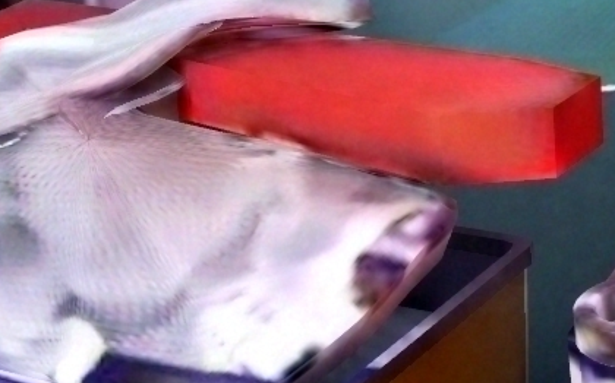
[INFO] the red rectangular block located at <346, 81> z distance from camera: 63.1 cm
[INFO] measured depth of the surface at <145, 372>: 60.6 cm
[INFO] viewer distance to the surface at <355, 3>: 68.3 cm
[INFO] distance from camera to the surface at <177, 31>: 65.8 cm
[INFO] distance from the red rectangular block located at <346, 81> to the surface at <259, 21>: 5.4 cm
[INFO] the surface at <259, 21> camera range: 67.1 cm
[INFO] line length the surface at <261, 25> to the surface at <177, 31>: 3.2 cm
